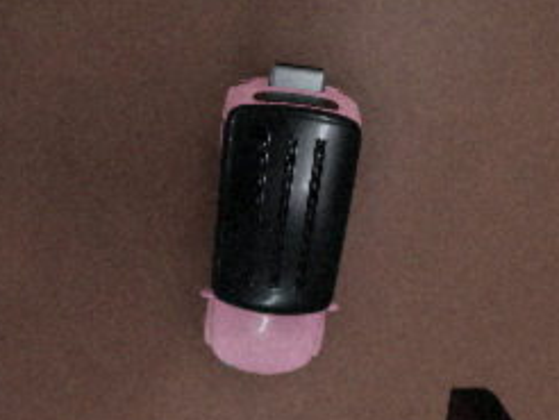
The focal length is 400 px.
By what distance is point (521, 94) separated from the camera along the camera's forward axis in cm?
16.0

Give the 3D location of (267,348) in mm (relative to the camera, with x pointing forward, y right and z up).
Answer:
(160, -5, -52)

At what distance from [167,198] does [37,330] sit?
0.097 metres

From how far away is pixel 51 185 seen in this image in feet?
0.573

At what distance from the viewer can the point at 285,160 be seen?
0.114 meters

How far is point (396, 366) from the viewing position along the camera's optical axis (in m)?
0.207

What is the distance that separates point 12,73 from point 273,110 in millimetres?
121

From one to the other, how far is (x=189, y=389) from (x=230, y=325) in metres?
0.078

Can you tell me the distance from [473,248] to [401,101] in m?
0.076

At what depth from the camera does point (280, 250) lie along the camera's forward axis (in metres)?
0.123

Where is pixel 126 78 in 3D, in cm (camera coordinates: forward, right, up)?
(15.9, -6.3, 5.5)

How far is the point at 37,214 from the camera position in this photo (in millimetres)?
179

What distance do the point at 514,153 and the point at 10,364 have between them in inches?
10.20

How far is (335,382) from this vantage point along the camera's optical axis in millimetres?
210

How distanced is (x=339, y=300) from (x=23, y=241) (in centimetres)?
14.9

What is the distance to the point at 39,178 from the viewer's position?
0.173 meters

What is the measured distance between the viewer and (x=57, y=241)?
184 mm

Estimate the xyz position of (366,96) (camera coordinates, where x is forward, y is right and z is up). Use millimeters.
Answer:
(161, 36, 48)
